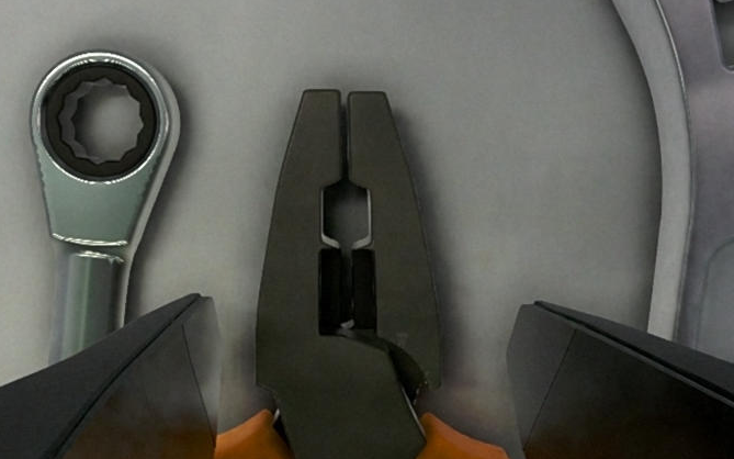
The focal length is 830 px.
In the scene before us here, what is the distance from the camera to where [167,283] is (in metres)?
0.122

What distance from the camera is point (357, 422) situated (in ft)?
0.366

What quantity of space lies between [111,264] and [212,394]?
26 millimetres

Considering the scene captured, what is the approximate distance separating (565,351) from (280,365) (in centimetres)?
3.8

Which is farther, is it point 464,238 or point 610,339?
point 464,238

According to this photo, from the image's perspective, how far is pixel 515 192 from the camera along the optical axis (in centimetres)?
12.3

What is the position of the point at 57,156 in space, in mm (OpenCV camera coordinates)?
(-43, -10, 113)

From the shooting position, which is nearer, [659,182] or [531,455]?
[531,455]

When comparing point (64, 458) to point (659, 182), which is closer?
point (64, 458)

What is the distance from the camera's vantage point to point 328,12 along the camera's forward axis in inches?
4.71

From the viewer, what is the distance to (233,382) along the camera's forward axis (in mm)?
124

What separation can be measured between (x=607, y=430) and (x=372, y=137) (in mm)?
47

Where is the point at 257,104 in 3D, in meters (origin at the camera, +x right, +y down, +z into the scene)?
(-0.016, -0.018, 0.120)

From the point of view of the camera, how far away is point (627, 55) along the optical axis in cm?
12.2

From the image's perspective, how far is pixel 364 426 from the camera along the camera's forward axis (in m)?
0.112

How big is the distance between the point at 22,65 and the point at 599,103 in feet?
0.277

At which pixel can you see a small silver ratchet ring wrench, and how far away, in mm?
(115, 219), 114 mm

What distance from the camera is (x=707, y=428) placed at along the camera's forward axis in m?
0.065
